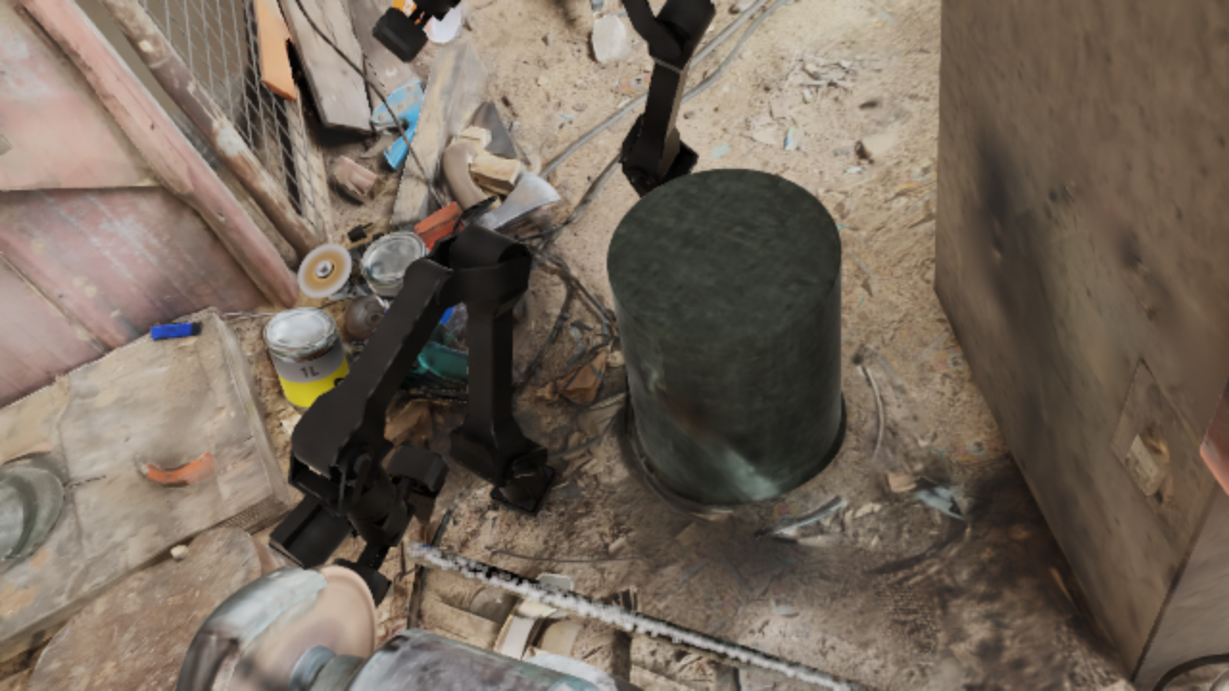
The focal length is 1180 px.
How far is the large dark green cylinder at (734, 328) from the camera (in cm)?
139.5
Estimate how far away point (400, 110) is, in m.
1.921
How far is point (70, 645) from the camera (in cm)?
133.6
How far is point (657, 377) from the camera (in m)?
1.298
